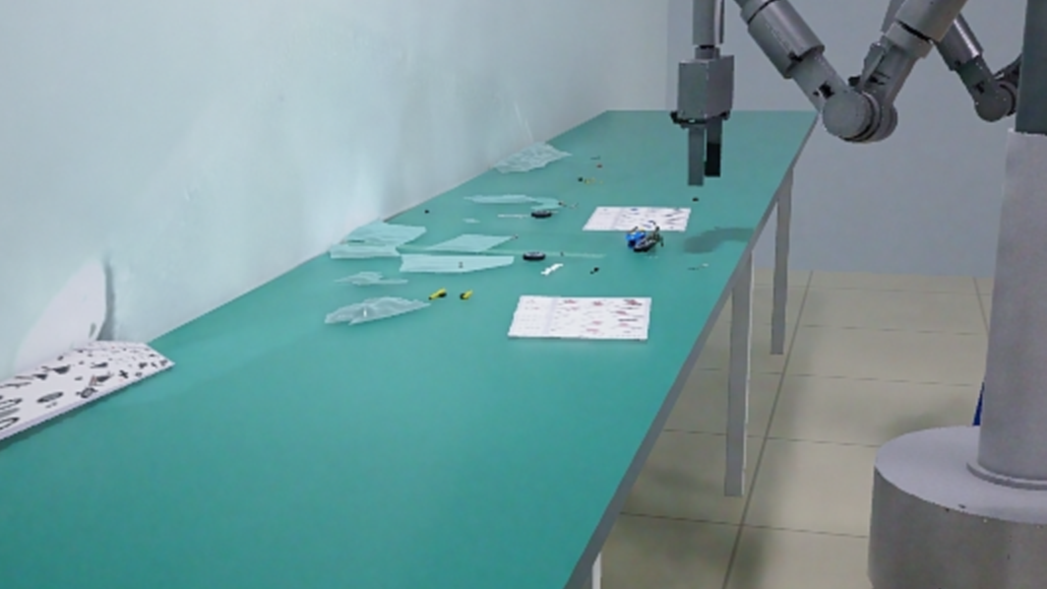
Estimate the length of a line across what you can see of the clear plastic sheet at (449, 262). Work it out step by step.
Physical span ≈ 16.2 cm
Edges: (403, 262), (511, 262)
Apparent span = 511 - 403 = 108 px
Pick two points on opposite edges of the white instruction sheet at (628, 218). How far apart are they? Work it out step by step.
Physical span ≈ 16.9 cm
Edges: (590, 218), (688, 218)
Apparent span = 688 - 590 = 98 px
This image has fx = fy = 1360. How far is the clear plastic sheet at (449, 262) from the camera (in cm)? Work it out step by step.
Distance = focal length · physical span / apparent span = 1360 · 16.2 / 108 = 204.0 cm
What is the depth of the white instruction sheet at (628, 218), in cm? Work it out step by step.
Distance = focal length · physical span / apparent span = 1360 · 16.9 / 98 = 234.5 cm
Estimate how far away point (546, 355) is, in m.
1.55
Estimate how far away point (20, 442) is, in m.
1.30
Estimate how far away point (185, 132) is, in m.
1.71
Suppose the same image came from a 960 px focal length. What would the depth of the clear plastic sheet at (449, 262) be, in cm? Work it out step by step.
Distance = focal length · physical span / apparent span = 960 · 16.2 / 108 = 144.0 cm
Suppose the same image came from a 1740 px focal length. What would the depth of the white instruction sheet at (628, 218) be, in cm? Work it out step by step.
Distance = focal length · physical span / apparent span = 1740 · 16.9 / 98 = 300.1 cm
